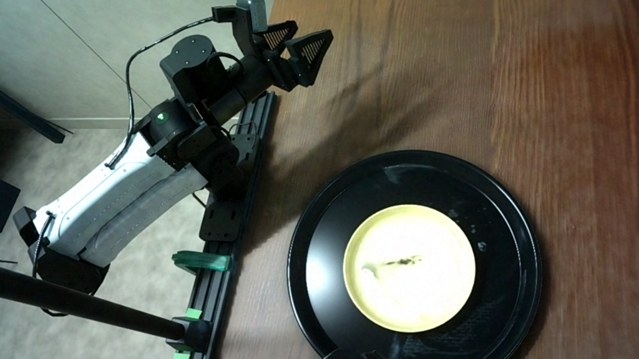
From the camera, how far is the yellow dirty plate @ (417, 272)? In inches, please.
The camera is 26.6 inches from the yellow dirty plate @ (417, 272).

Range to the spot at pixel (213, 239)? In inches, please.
Somewhere near 29.9 inches.

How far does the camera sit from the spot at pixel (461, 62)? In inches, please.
I'd say 32.4 inches.

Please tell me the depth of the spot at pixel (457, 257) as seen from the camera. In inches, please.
I'd say 26.4 inches.

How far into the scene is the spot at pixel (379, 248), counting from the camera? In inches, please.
The camera is 27.8 inches from the spot at pixel (379, 248).

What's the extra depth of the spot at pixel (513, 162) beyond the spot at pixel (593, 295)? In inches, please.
Close to 4.2 inches.

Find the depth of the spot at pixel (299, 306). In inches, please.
Somewhere near 27.1 inches.

